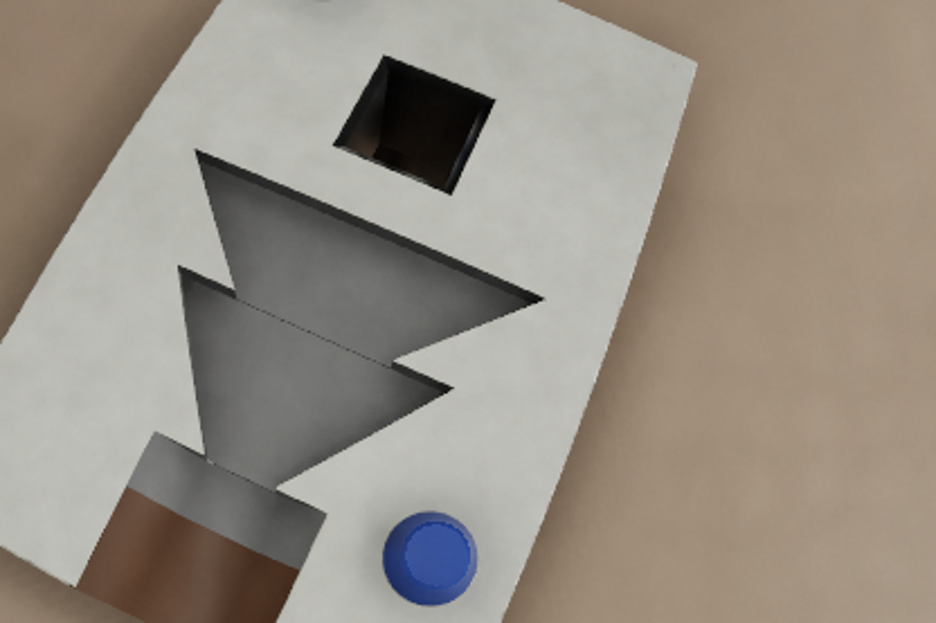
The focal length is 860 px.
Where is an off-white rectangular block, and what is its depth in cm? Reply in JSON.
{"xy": [313, 453], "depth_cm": 9.8}
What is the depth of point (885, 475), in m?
0.120
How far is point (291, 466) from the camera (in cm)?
9.7
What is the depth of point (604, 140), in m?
0.111
